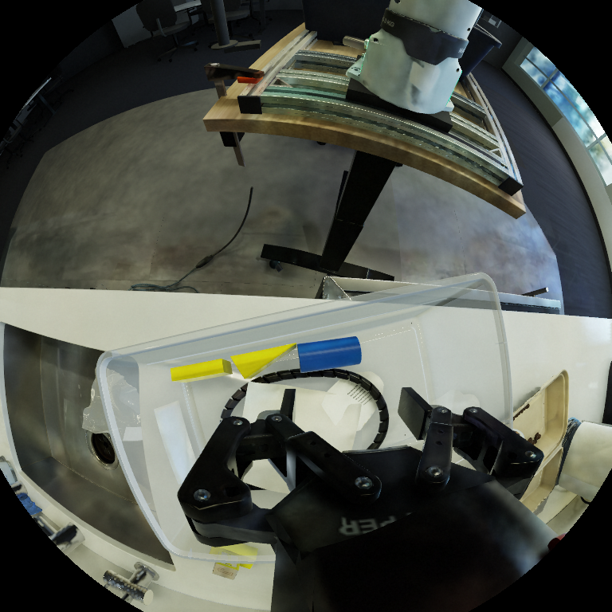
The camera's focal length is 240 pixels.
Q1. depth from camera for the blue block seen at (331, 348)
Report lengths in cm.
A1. approximately 22.1 cm

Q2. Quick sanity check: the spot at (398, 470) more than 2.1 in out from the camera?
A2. yes

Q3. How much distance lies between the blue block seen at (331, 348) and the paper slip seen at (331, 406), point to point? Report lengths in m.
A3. approximately 0.069 m

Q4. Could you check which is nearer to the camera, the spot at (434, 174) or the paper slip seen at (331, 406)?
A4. the paper slip seen at (331, 406)

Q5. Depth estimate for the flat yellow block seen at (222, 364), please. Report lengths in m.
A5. approximately 0.213 m

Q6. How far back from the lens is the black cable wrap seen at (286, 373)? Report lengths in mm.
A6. approximately 233 mm

